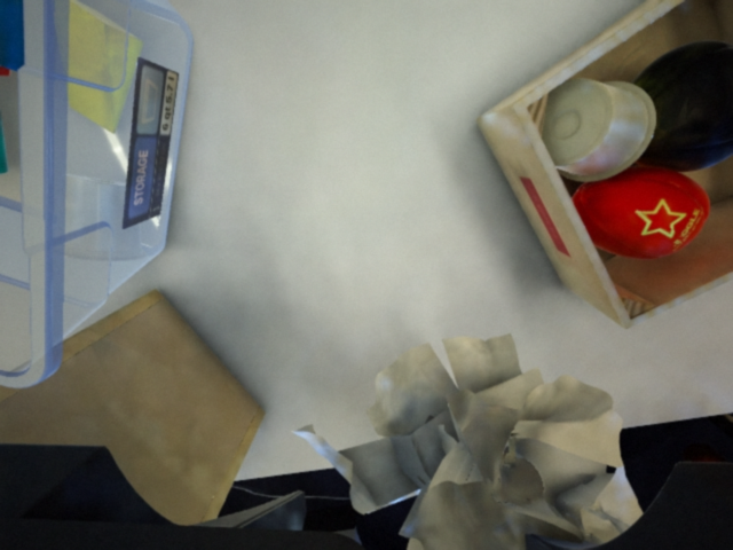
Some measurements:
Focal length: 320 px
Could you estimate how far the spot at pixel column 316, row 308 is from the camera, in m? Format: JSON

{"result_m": 0.249}

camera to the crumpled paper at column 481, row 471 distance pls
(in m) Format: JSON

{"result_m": 0.095}

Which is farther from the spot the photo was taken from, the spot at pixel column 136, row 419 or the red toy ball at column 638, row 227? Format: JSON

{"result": "spot at pixel column 136, row 419"}

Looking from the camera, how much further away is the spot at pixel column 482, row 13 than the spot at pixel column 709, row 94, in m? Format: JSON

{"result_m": 0.035}

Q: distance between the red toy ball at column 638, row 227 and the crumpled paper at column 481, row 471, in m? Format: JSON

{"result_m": 0.150}

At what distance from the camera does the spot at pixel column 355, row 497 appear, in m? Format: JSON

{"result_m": 0.119}

